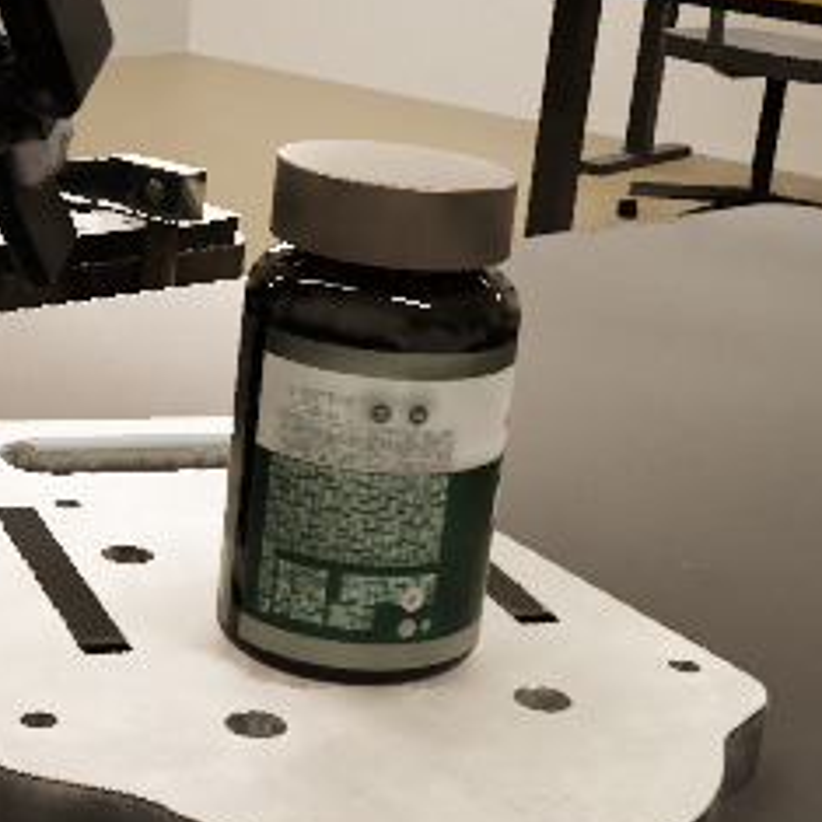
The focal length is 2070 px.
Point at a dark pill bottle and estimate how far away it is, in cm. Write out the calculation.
Location: (313, 459)
Edges: (230, 454), (499, 485)
Span in the image = sqrt((499 - 230)^2 + (485 - 454)^2) = 271 px
Actual span: about 6.2 cm
Depth = focal length * actual span / span in the image = 2070 * 6.2 / 271 = 47.4 cm
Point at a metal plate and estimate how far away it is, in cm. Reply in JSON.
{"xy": [585, 704], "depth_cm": 47.7}
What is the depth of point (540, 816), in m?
0.422
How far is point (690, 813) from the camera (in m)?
0.431
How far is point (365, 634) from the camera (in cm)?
46.4
